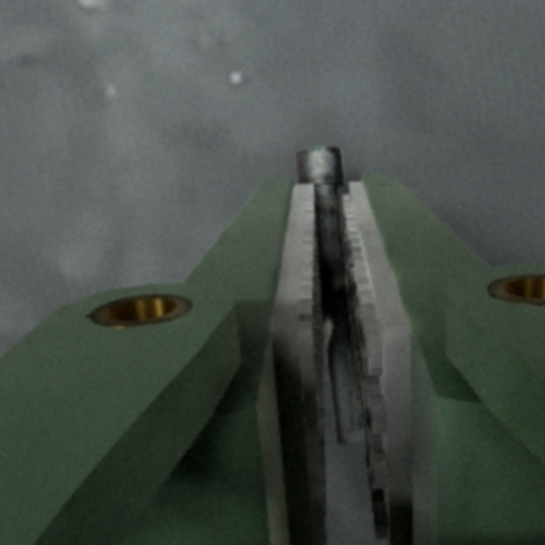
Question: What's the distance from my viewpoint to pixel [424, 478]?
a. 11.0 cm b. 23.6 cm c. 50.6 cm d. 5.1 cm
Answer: d. 5.1 cm

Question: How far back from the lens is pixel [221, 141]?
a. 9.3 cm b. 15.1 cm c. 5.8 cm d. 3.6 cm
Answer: b. 15.1 cm

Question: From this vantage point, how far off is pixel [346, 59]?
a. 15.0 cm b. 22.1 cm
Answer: a. 15.0 cm

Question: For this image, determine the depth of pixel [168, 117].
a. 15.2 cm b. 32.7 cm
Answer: a. 15.2 cm

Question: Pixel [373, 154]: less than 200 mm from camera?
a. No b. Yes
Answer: b. Yes

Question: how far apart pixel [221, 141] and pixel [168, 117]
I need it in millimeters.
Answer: 11 mm

